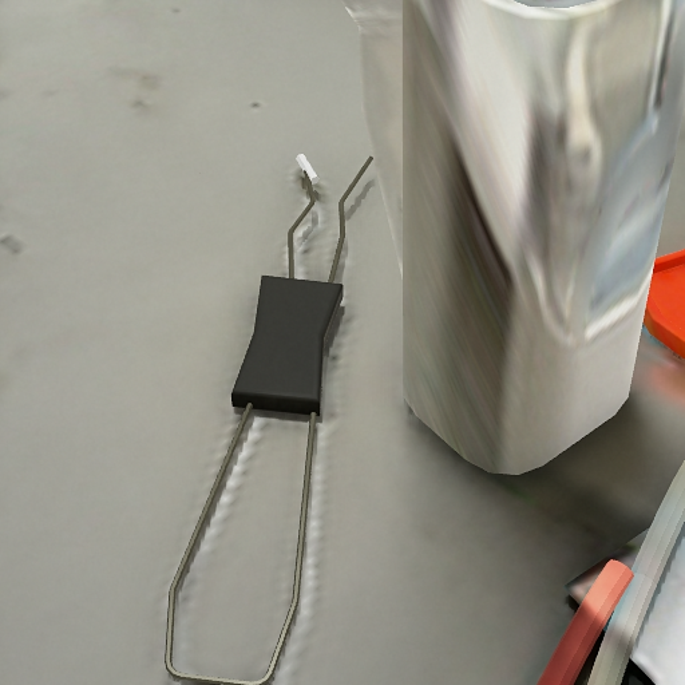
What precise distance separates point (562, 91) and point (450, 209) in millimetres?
35

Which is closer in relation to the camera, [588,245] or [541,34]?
[541,34]

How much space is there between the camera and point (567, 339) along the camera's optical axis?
0.237 meters

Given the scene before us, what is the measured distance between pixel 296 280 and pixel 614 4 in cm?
11.9

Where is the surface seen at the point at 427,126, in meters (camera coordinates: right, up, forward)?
(0.014, 0.035, 0.214)

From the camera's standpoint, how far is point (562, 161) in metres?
0.203

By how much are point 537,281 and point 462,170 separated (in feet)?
0.077

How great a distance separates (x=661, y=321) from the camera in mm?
284

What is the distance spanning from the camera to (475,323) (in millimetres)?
234

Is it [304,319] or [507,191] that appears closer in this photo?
[507,191]

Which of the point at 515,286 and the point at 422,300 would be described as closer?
the point at 515,286

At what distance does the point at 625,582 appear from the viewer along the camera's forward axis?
0.234 metres

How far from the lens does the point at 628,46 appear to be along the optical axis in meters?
0.195

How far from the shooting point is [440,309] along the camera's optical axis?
24.1 cm

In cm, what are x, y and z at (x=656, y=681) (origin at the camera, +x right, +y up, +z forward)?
(5.4, -5.8, 22.7)

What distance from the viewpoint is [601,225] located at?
0.221 m

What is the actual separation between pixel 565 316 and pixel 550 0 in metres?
0.055
